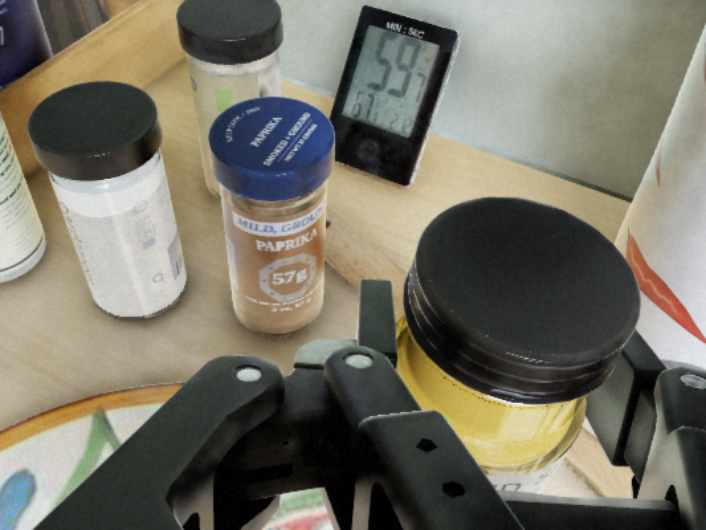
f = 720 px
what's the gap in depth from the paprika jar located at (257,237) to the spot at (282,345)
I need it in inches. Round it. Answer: Estimated 2 in.
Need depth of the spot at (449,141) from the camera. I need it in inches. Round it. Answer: 18 in or so.
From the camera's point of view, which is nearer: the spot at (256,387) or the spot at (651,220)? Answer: The spot at (256,387) is the nearer one.
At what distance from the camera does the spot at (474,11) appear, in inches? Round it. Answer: The camera is 16 in from the spot at (474,11).
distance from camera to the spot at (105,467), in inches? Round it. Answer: Estimated at 4 in.
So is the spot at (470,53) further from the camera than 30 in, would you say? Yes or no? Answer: no
